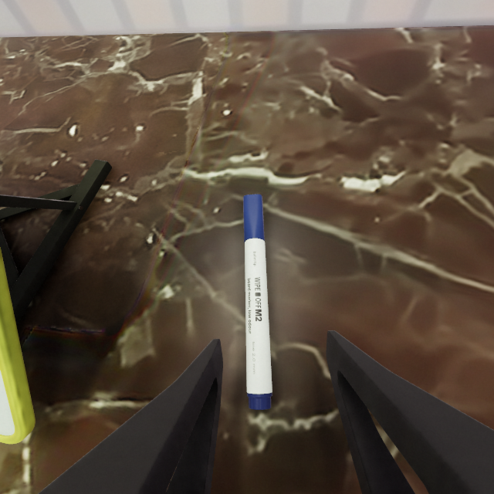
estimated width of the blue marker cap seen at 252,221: 0.6 inches.
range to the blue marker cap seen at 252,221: 7.6 inches.
